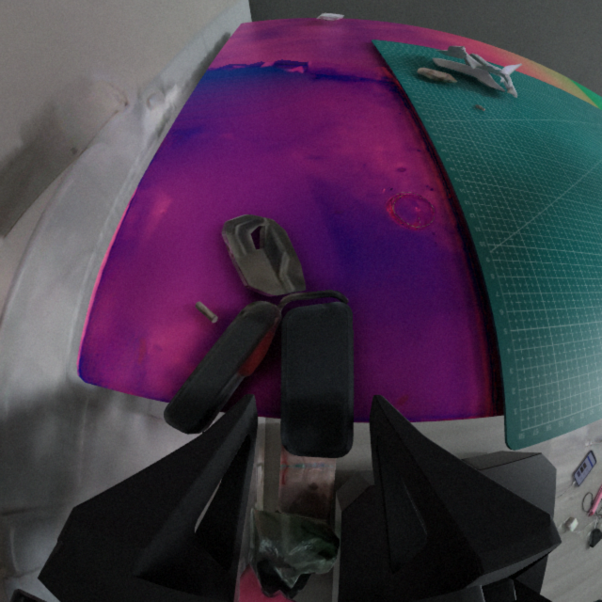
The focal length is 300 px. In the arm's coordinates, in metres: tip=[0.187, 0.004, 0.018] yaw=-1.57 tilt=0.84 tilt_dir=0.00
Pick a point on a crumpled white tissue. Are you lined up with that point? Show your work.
Crumpled white tissue: pixel (483, 74)
Where the gripper would land if it went straight down: (313, 408)
Offset right in the image ≈ 0.196 m
Offset up in the image ≈ 0.318 m
Image right, in the arm's axes = (cos(yaw), sin(yaw)) = (cos(-1.57), sin(-1.57)) = (0.001, -1.000)
Image up, in the arm's axes = (-sin(yaw), cos(yaw)) = (1.000, 0.001)
Move = offset right · image right + offset up · image up = 0.196 · (0.001, -1.000) + 0.318 · (1.000, 0.001) = (0.318, -0.196) m
Goal = tip + move = (0.187, 0.004) + (0.318, -0.196) = (0.505, -0.192) m
Length of the move = √(0.318² + (-0.196)²) = 0.374 m
Lined up (within 0.02 m)? 0.374 ≥ 0.02, so no
